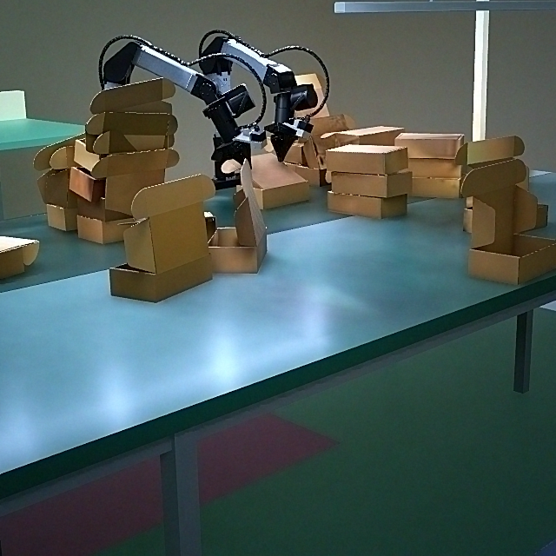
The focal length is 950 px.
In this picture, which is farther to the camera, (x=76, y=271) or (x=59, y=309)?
(x=76, y=271)

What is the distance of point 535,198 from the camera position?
1.992 meters

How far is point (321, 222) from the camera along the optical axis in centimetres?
246.4

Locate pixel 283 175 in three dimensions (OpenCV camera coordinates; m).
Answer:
(0.016, -0.295, 2.739)

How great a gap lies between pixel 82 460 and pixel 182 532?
0.790 feet

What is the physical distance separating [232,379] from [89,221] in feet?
3.315

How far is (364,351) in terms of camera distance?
1551 mm

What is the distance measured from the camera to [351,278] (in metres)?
1.934

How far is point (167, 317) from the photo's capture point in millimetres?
1704

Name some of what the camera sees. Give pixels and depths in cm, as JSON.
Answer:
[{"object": "brown box", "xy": [493, 194], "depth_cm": 195.3}, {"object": "closed box", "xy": [402, 182], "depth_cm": 249.2}, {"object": "open box", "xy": [227, 251], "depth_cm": 197.5}]

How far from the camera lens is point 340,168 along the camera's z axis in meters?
2.527

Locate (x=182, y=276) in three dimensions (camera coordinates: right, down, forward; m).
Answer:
(-0.186, -0.003, 1.856)

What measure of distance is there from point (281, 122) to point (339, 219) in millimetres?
433

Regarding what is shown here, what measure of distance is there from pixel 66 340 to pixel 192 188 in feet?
1.431

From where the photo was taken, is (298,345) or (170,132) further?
(170,132)

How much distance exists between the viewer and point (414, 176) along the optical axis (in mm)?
2784

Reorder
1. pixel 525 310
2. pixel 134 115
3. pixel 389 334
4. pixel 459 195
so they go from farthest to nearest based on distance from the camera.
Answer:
pixel 459 195 > pixel 134 115 > pixel 525 310 > pixel 389 334

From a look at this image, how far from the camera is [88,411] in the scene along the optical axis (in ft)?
4.268
